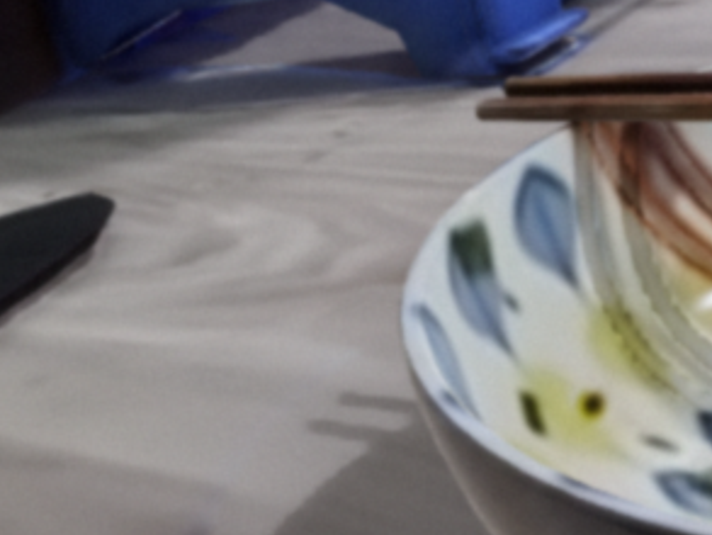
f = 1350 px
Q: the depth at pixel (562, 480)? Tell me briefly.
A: About 6.5 in.
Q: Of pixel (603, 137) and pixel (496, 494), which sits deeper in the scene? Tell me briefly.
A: Pixel (603, 137), by depth.
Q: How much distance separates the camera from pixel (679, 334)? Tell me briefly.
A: Depth: 11.0 in.
